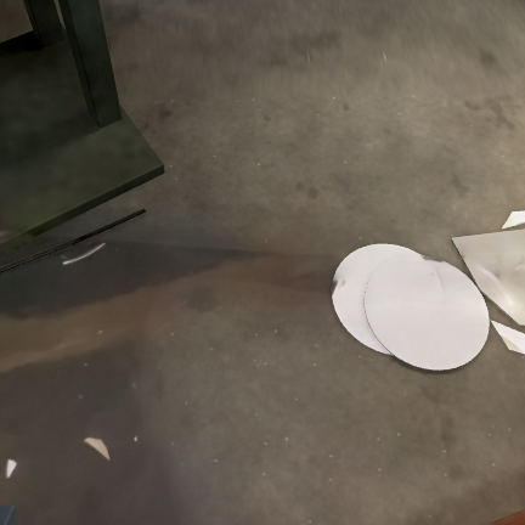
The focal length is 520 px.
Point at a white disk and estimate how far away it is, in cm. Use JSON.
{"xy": [429, 309], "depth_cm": 86.2}
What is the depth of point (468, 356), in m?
0.825
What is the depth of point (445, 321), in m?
0.852
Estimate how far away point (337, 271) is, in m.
0.895
